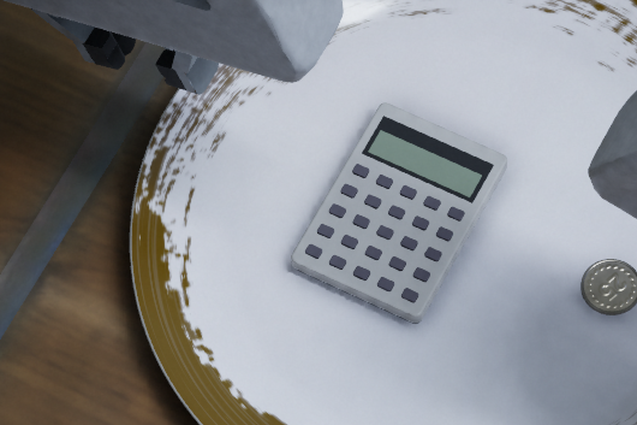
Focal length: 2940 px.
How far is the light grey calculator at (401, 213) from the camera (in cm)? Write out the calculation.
Real size ≈ 5.9 cm
Edges: (337, 177), (462, 247)
Size in the image = √((462 - 337)² + (247 - 177)²) = 143 px
Depth = focal length × real size / size in the image = 2940 × 5.9 / 143 = 121.3 cm
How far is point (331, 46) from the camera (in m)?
1.212
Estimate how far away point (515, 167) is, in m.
1.190
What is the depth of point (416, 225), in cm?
116.7
